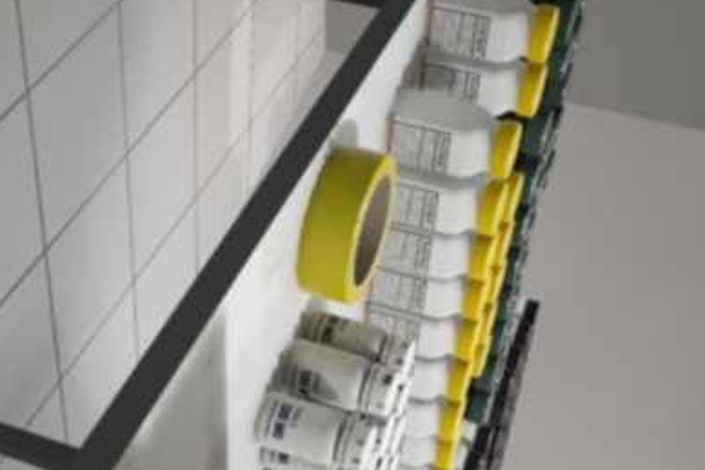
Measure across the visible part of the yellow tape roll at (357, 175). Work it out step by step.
Physical size ≈ 10.5 cm
Opposite edges: (326, 299), (364, 149)
Apparent size = sqrt((364 - 326)^2 + (299 - 149)^2) = 155 px
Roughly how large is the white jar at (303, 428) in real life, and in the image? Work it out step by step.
Physical size ≈ 6.0 cm
Opposite edges: (256, 414), (339, 440)
Apparent size = sqrt((339 - 256)^2 + (440 - 414)^2) = 87 px
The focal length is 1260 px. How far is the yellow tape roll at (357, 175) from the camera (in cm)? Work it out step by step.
Depth = focal length * physical size / apparent size = 1260 * 10.5 / 155 = 85.4 cm
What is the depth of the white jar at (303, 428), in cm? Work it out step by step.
Depth = focal length * physical size / apparent size = 1260 * 6.0 / 87 = 86.9 cm
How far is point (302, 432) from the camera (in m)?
0.851
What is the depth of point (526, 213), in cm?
120.4
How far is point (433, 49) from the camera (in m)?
1.047
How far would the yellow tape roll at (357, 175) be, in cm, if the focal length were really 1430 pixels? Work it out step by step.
Depth = focal length * physical size / apparent size = 1430 * 10.5 / 155 = 96.9 cm
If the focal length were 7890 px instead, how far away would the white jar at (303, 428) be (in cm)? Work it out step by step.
Depth = focal length * physical size / apparent size = 7890 * 6.0 / 87 = 544.1 cm
